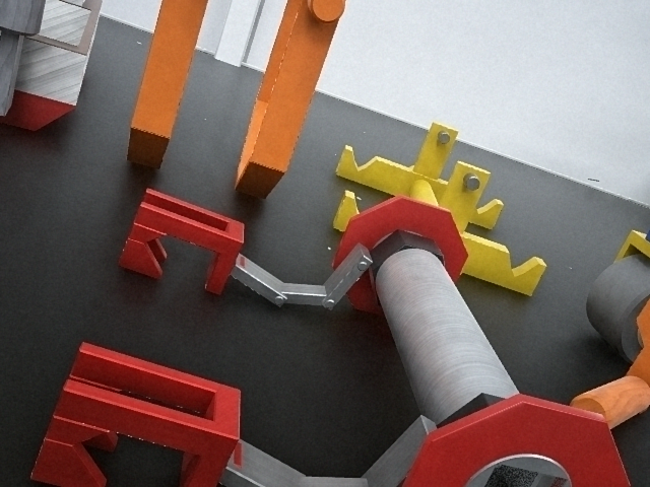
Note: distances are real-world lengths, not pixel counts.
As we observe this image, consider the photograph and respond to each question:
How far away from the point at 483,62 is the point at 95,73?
353 millimetres

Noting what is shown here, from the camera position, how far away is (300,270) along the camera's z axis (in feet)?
0.793

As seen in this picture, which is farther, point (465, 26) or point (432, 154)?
point (465, 26)

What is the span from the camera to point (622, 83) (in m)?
0.620

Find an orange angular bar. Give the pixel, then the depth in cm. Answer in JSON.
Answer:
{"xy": [270, 157], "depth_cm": 24.7}

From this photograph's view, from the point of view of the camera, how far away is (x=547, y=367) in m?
0.240

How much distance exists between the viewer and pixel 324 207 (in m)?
0.316

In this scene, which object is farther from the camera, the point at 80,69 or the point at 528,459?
the point at 80,69

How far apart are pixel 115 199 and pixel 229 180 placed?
0.233 feet

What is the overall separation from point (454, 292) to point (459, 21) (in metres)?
0.464

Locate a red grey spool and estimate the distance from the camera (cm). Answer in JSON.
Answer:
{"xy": [389, 268], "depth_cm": 20.0}

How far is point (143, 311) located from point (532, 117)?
525mm

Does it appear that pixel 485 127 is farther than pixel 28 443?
Yes

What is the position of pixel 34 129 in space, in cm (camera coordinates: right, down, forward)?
(-11.7, -4.6, 27.3)

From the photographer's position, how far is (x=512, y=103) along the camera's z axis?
62.1 cm

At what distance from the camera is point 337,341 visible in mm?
204

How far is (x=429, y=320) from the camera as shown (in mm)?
168

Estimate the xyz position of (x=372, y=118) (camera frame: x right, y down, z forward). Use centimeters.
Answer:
(4.1, -10.8, 58.3)

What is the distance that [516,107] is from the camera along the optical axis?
2.042ft
